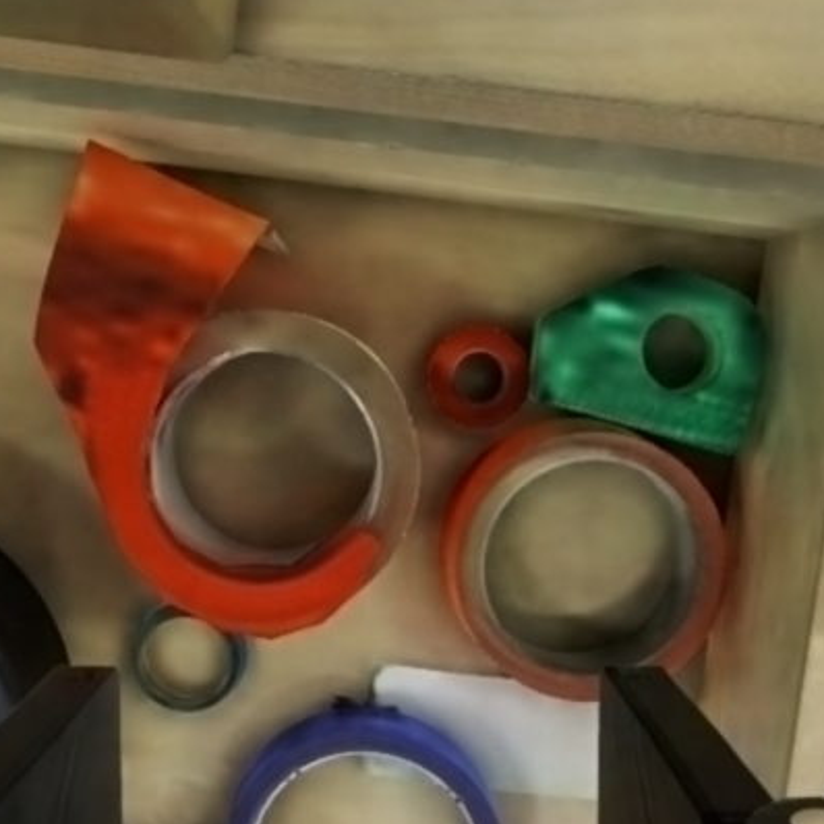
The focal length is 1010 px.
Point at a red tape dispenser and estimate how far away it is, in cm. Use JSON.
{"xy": [110, 388], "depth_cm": 29.0}
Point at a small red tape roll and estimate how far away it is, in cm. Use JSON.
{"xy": [473, 415], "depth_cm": 33.3}
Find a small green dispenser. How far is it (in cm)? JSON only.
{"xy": [599, 348], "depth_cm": 31.9}
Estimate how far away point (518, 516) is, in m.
0.348
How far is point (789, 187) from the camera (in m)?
0.262
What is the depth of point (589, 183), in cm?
27.7
